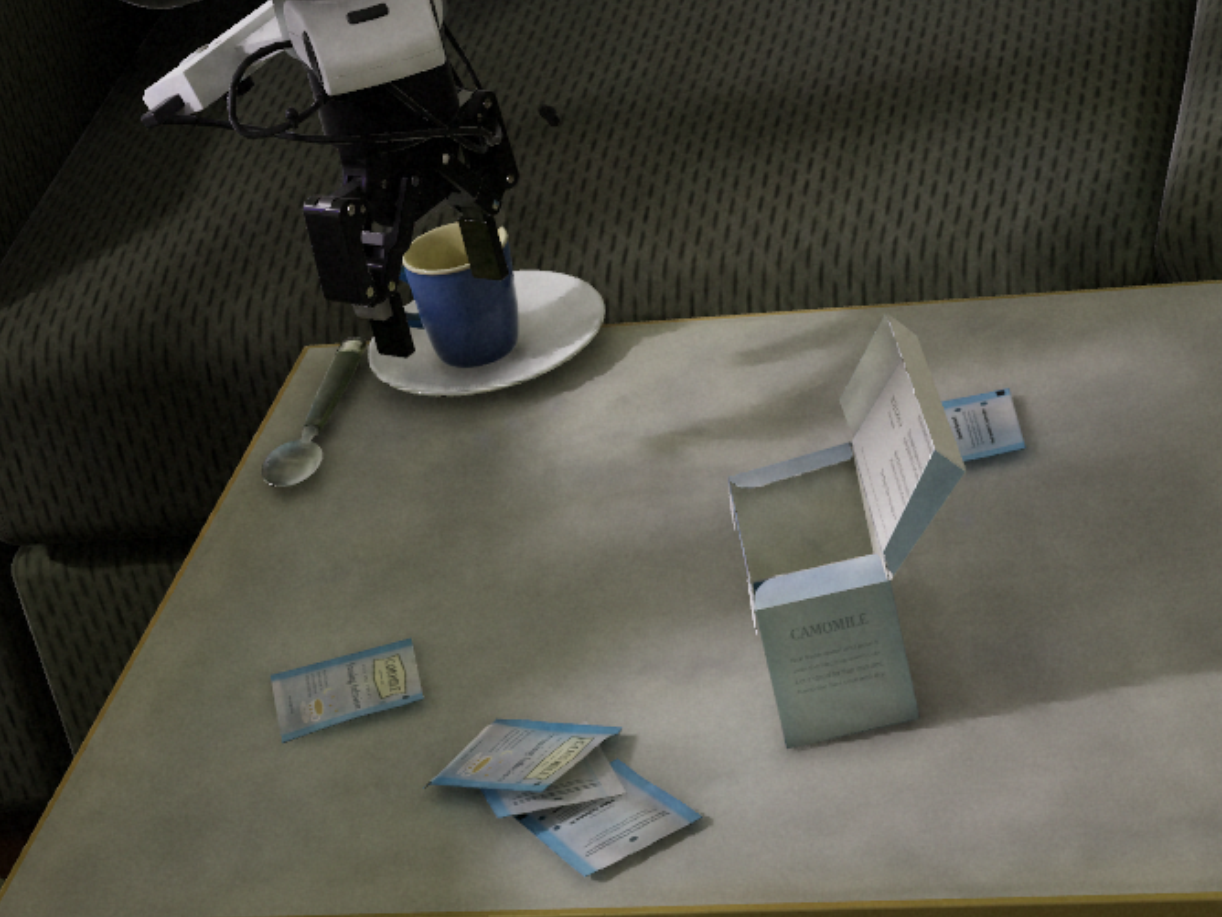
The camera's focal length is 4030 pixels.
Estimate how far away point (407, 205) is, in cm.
213.8
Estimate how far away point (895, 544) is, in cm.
188.7
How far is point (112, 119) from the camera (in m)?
2.785
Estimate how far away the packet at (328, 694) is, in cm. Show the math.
Real size ≈ 7.5 cm
Opposite edges: (276, 709), (417, 671)
Apparent size = √((417 - 276)² + (709 - 671)²) = 146 px
Distance from the camera = focal length · real size / apparent size = 4030 · 7.5 / 146 = 207.0 cm
